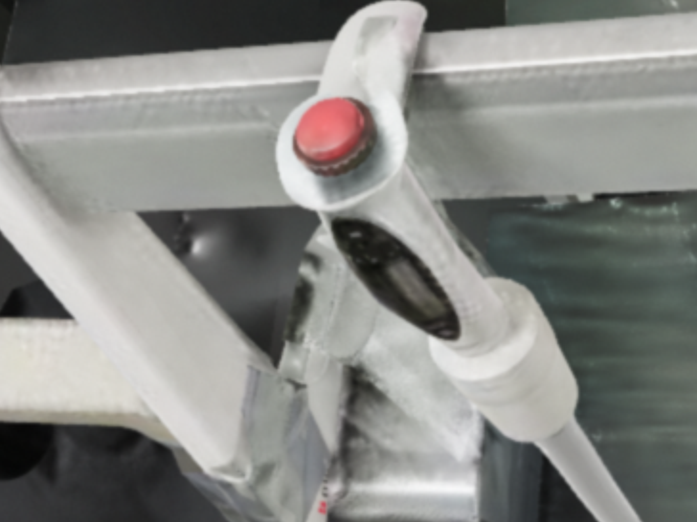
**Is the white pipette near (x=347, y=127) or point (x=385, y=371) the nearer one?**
white pipette near (x=347, y=127)

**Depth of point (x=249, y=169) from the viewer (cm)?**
47.6

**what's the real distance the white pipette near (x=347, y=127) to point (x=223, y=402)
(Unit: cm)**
21.5

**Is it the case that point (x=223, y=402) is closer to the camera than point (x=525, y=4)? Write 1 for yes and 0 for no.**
1

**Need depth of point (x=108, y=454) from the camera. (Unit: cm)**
83.8

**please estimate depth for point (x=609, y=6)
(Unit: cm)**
86.0

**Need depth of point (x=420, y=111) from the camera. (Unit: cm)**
43.7

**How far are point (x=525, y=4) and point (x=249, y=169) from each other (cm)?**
44.0

